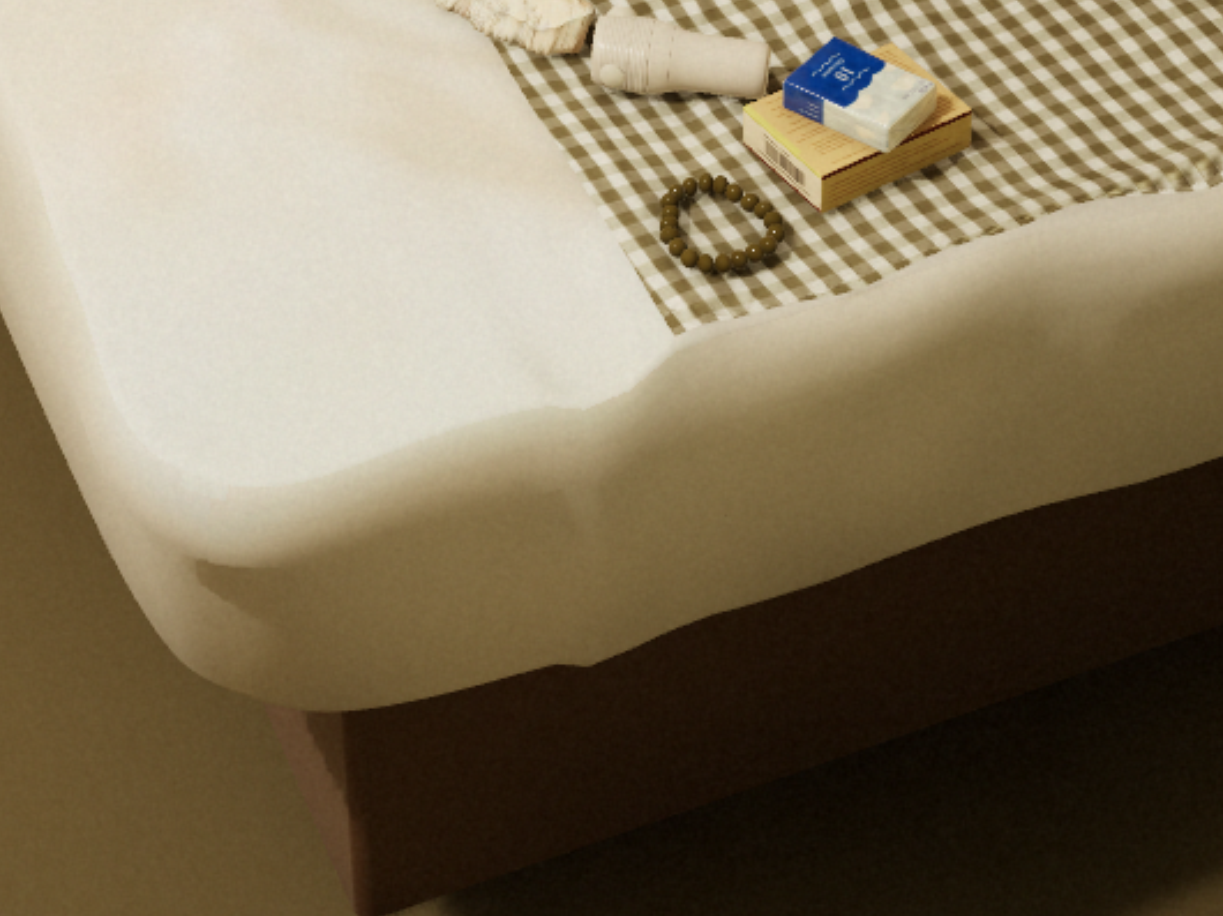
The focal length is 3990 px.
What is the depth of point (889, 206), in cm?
223.7
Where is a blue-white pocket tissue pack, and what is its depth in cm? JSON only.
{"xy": [882, 121], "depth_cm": 221.9}
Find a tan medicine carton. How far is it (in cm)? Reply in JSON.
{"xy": [822, 178], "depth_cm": 221.7}
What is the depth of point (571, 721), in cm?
257.0
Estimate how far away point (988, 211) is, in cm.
222.6
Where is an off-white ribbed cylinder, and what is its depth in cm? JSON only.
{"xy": [654, 65], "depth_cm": 229.5}
